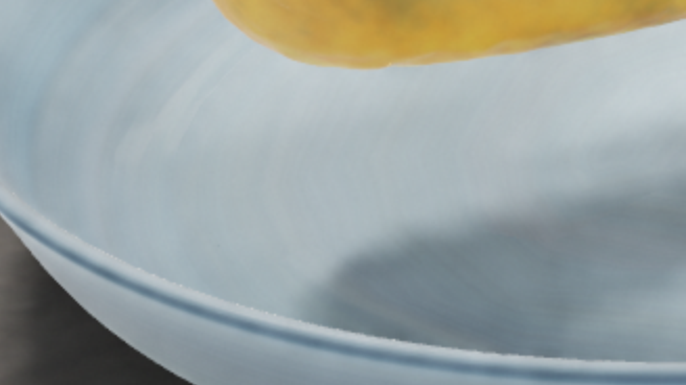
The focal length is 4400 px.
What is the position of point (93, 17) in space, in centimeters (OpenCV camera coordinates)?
(-3.0, -2.1, 53.0)

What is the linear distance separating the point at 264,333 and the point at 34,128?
0.290 feet

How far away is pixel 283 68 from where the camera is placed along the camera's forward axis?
0.531 m

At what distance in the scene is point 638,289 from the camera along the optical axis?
0.471 m

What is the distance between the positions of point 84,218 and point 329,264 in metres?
0.029

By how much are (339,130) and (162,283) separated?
0.084 metres

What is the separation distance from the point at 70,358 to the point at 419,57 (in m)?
0.051

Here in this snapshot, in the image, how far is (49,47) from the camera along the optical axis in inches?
20.46

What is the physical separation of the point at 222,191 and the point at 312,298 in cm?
3.0

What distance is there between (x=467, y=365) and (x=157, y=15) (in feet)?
0.443

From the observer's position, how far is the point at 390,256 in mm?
484

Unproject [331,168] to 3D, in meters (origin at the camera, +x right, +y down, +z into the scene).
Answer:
(-0.001, -0.003, 0.505)

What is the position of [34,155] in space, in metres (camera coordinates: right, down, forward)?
(-0.035, -0.004, 0.500)

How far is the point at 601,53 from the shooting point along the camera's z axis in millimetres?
525

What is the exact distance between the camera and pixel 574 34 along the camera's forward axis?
1.548 ft

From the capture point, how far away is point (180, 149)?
20.22 inches

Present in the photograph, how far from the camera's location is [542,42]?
1.550ft

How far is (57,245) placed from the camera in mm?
444
